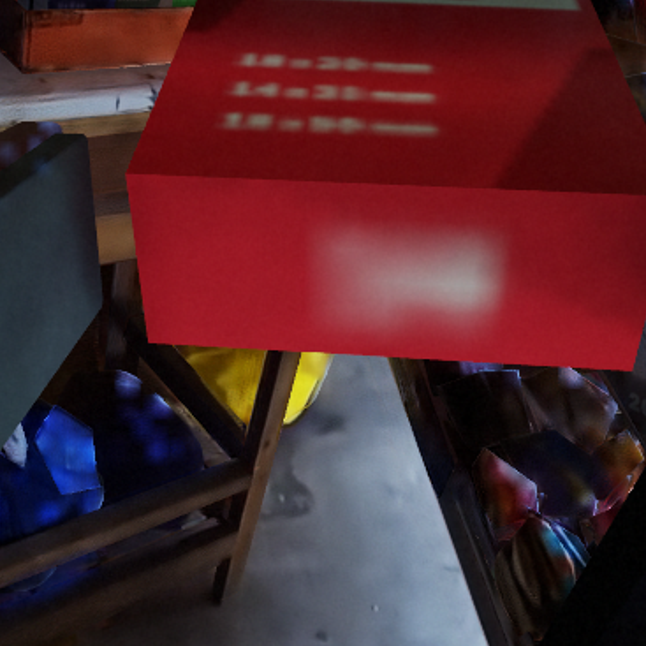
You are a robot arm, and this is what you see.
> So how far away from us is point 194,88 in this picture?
About 10.5 cm.
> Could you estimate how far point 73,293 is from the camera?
About 9.7 cm.
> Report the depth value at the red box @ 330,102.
About 10.3 cm.
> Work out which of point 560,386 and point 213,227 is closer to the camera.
Point 213,227.
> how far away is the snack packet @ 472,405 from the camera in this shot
About 105.1 cm.
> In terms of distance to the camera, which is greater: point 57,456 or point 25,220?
Point 57,456.
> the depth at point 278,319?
About 10.0 cm.
